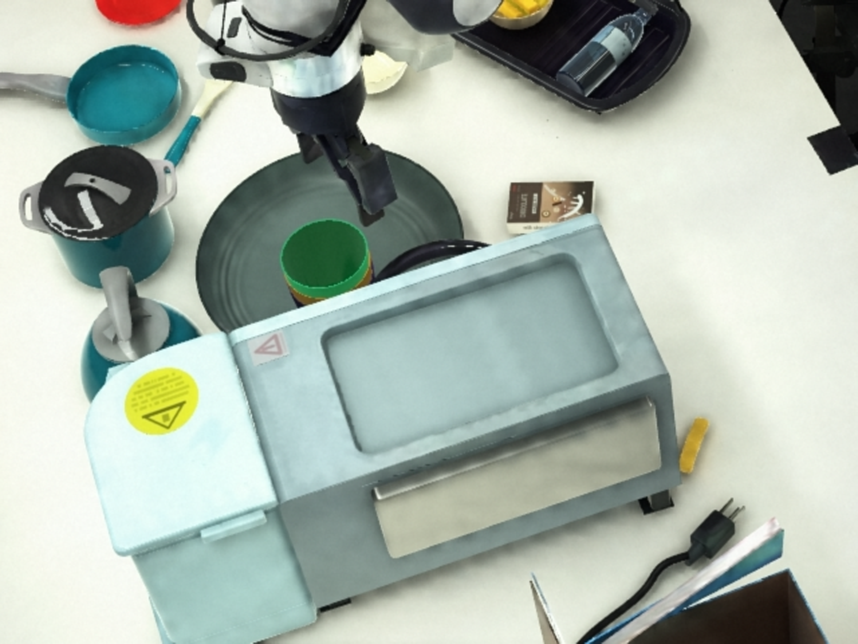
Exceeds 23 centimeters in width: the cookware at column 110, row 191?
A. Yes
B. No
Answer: B
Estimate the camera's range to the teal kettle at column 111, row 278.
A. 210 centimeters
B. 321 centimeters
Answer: A
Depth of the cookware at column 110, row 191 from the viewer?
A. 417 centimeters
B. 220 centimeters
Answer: B
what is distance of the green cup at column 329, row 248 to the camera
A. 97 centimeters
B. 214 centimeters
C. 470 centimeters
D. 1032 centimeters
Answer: B
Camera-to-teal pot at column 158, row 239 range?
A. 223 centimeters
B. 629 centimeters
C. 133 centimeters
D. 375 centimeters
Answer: A
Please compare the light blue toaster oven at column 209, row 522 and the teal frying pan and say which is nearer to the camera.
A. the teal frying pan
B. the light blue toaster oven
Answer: B
